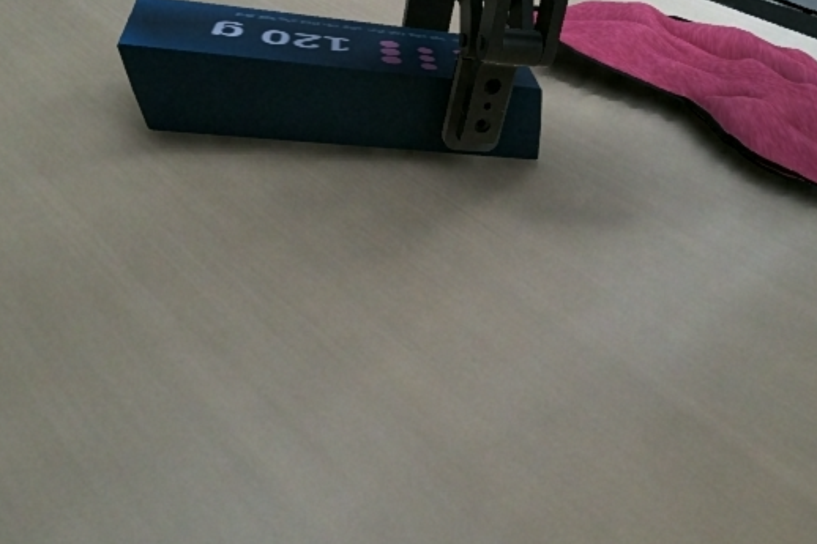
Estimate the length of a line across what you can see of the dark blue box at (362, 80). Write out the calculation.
Real size ~ 15.7 cm
Endpoints: (121, 60), (542, 95)
Size in the image = sqrt((542 - 121)**2 + (95 - 60)**2) = 422 px
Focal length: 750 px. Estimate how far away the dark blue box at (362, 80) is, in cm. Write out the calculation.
Distance from the camera = focal length * real size / size in the image = 750 * 15.7 / 422 = 27.9 cm
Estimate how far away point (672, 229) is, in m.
0.291
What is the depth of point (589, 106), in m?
0.389
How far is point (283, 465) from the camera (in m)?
0.163
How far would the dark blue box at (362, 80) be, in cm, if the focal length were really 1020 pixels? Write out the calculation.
Distance from the camera = focal length * real size / size in the image = 1020 * 15.7 / 422 = 37.9 cm
